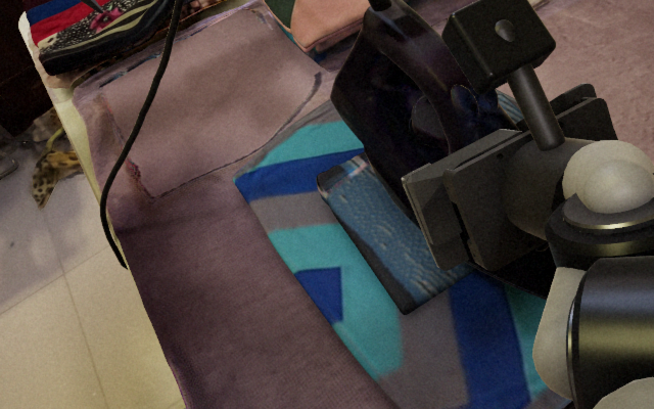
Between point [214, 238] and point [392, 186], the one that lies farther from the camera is point [214, 238].
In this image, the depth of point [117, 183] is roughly 59.3 centimeters.
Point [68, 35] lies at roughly 70.8 centimeters from the camera.
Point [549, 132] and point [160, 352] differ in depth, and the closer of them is point [549, 132].
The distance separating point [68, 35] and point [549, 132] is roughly 66.7 centimeters.
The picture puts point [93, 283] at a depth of 146.0 centimeters.
